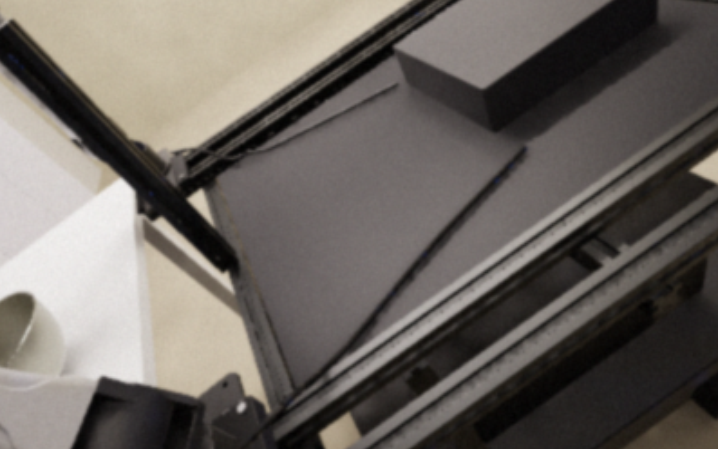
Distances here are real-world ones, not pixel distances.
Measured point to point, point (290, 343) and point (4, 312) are 492 mm apart.
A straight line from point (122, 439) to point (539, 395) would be 712 mm long.
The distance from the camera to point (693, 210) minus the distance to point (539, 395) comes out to -424 mm.
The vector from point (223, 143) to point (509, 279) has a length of 644 mm.
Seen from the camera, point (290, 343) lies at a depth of 490 mm.
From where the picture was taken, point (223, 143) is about 865 mm away.
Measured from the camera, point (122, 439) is 300 mm away.
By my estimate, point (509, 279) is 409 mm from the camera.
